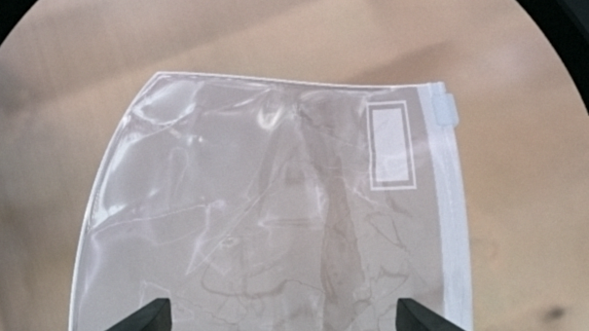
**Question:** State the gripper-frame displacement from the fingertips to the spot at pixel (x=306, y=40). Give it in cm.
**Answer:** right by 1.3; up by 8.2; forward by 11.3

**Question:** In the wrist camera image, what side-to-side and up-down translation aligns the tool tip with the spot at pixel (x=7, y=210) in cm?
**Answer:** left by 12.7; up by 0.5

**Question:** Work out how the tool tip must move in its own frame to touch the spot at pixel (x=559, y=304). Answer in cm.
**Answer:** right by 12.4; down by 3.3; forward by 5.9

